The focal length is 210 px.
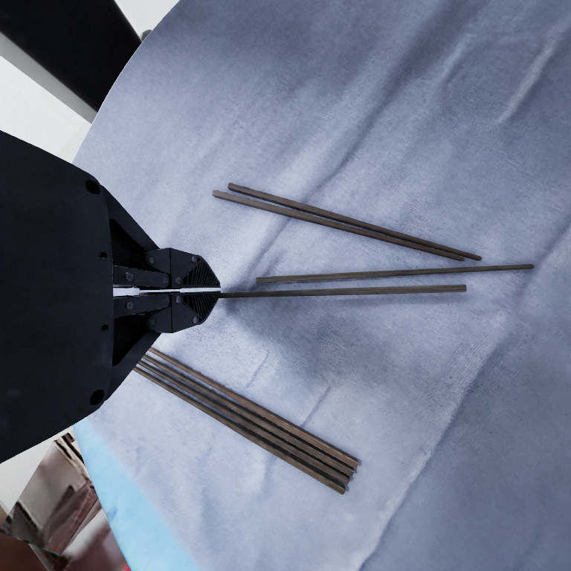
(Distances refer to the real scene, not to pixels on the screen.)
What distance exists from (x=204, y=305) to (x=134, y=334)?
0.059m

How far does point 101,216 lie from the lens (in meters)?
0.069

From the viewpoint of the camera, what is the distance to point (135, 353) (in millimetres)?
103

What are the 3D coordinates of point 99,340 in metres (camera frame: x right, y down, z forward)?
(-0.060, 0.018, 0.067)

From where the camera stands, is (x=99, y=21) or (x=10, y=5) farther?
(x=99, y=21)

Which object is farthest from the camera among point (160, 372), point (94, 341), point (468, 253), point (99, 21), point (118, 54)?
point (118, 54)

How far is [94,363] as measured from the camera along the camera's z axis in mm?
65

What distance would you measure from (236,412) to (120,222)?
0.650 ft

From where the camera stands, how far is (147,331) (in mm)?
111

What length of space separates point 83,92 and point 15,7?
0.086 meters

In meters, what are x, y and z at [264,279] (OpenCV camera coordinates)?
(-0.021, -0.006, 0.206)

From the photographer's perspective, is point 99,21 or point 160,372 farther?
point 99,21

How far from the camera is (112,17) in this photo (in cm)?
31.0

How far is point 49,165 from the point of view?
0.056 meters

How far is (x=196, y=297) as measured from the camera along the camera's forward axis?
0.498 feet

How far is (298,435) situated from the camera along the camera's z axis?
0.200 metres

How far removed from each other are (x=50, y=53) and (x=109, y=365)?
46.7 cm
